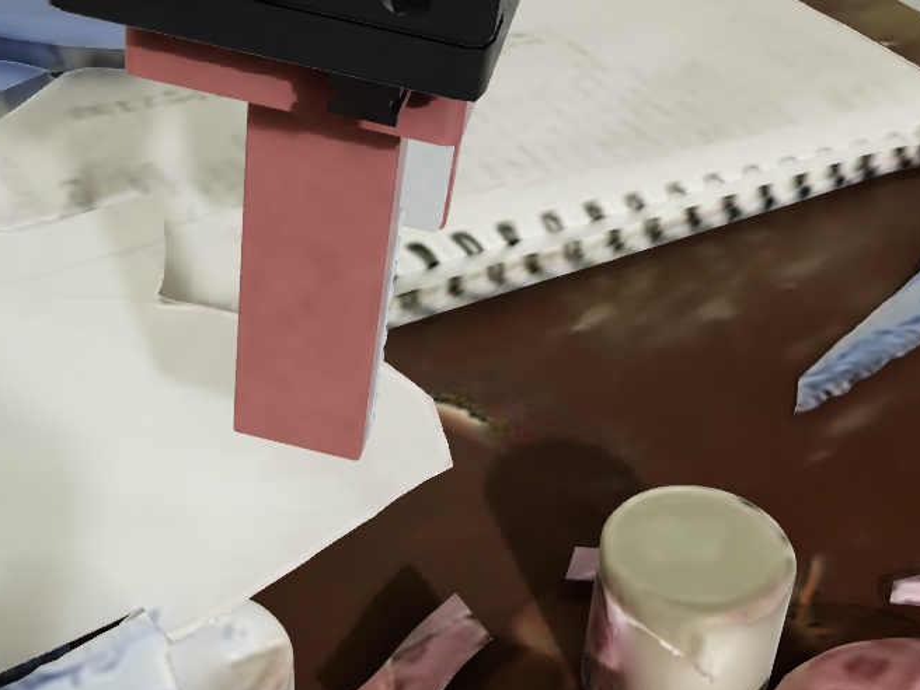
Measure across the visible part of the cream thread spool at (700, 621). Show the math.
Physical span ≈ 3.5 cm
Opposite edges: (591, 594), (778, 641)
Apparent span = √((778 - 591)² + (641 - 594)²) = 193 px
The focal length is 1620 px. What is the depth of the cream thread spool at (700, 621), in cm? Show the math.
Distance = focal length × physical span / apparent span = 1620 × 3.5 / 193 = 29.4 cm
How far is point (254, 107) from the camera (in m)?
0.197
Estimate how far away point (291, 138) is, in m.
0.199
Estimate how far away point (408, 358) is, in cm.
40.9
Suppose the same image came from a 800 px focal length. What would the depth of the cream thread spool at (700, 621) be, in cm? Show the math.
Distance = focal length × physical span / apparent span = 800 × 3.5 / 193 = 14.5 cm
